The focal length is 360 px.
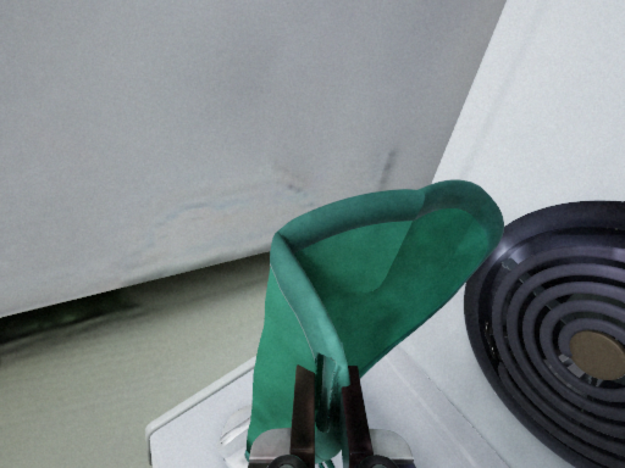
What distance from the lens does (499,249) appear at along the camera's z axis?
26.9cm

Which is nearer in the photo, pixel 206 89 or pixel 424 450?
pixel 424 450

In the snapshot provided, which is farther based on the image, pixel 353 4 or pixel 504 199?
pixel 353 4

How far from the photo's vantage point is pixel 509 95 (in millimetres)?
244

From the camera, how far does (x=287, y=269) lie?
4.38 inches

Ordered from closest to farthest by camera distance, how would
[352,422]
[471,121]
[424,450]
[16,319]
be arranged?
[352,422] → [471,121] → [424,450] → [16,319]

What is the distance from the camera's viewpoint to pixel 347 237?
12.4 cm

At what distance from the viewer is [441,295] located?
0.740 ft

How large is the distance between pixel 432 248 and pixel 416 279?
0.026m

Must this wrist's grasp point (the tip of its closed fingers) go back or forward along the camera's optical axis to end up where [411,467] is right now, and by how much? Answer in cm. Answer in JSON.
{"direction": "back", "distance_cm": 3.9}

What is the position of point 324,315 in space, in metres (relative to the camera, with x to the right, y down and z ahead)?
(0.004, 0.026, 0.115)

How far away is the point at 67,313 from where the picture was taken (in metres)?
0.526

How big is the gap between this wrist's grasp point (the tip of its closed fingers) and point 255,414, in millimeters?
67

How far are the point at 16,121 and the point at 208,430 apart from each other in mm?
300

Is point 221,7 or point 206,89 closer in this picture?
point 221,7

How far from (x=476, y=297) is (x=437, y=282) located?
0.114m

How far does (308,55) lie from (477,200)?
0.330 m

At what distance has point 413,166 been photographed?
25.31 inches

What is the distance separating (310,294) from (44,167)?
0.342 meters

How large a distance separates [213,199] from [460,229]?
35.1 cm

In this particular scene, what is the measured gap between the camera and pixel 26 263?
37.7cm

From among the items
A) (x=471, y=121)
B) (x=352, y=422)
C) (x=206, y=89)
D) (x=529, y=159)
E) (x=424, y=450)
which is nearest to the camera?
(x=352, y=422)

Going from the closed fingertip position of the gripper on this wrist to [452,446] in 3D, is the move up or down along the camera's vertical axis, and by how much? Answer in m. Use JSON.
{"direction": "down", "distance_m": 0.138}

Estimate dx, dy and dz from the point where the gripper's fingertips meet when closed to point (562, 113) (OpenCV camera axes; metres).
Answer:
(0.147, -0.132, 0.081)

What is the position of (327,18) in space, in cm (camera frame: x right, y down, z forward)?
(1.7, -23.7, 40.0)

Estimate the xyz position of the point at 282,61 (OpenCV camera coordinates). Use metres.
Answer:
(-0.033, -0.190, 0.401)

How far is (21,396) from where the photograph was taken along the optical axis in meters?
0.425
